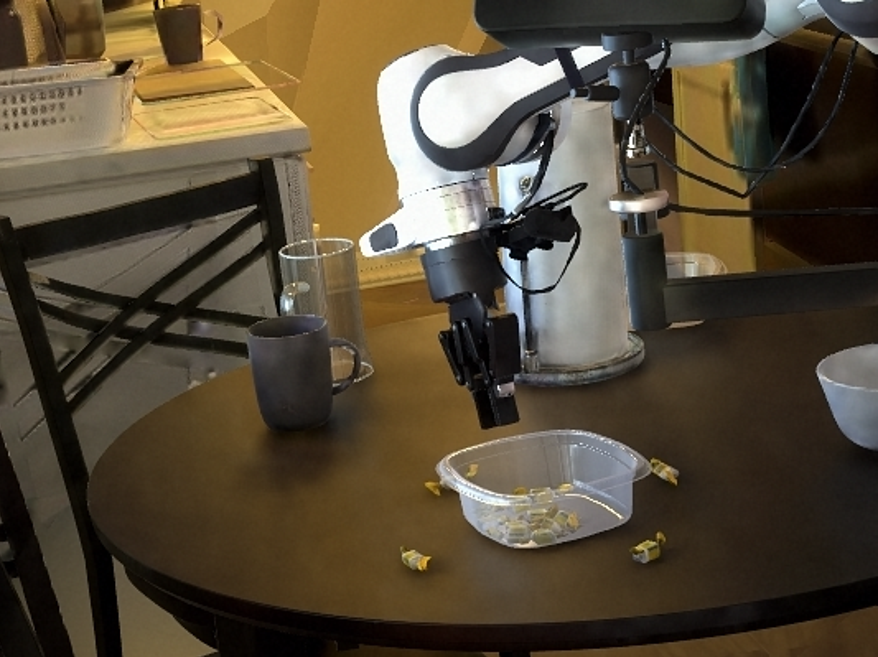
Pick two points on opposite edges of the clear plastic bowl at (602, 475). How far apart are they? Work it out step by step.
Real size ≈ 17.6 cm
Opposite edges: (461, 504), (652, 466)
Size in pixels = √((652 − 461)² + (504 − 466)²) = 195 px
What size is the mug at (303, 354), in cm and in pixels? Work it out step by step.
Real size ≈ 12.8 cm
Opposite edges: (297, 314), (316, 426)
Size in pixels = √((316 − 297)² + (426 − 314)²) = 114 px
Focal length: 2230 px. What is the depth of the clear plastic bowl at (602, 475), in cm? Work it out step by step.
Depth = focal length × real size ÷ size in pixels = 2230 × 17.6 ÷ 195 = 201.3 cm
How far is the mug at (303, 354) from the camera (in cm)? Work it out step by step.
Depth = focal length × real size ÷ size in pixels = 2230 × 12.8 ÷ 114 = 250.4 cm
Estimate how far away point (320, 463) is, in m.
2.276
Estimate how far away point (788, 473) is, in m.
2.083
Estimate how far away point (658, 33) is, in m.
1.353
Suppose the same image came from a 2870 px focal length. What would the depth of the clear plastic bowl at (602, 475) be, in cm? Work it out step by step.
Depth = focal length × real size ÷ size in pixels = 2870 × 17.6 ÷ 195 = 259.0 cm
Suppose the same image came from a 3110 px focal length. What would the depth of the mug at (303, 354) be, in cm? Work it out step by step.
Depth = focal length × real size ÷ size in pixels = 3110 × 12.8 ÷ 114 = 349.2 cm
